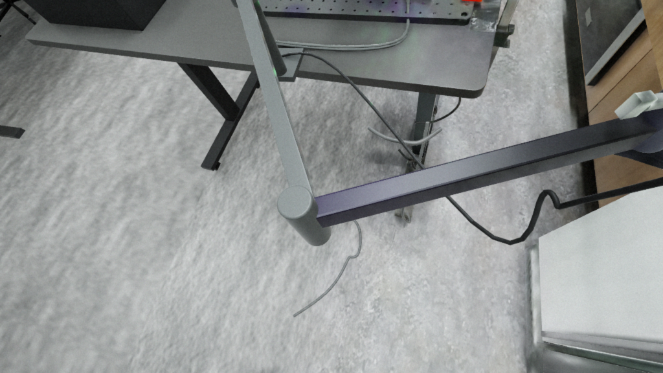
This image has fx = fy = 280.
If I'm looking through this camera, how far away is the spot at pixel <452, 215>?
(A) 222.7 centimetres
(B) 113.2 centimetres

(B) 113.2 centimetres

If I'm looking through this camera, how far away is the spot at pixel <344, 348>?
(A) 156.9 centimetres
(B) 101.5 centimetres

(B) 101.5 centimetres

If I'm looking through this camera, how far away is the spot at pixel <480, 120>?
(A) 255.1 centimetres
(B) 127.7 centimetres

(B) 127.7 centimetres

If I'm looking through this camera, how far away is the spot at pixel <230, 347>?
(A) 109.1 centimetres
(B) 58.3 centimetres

(A) 109.1 centimetres

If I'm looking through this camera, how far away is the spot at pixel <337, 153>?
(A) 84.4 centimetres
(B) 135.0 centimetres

(B) 135.0 centimetres

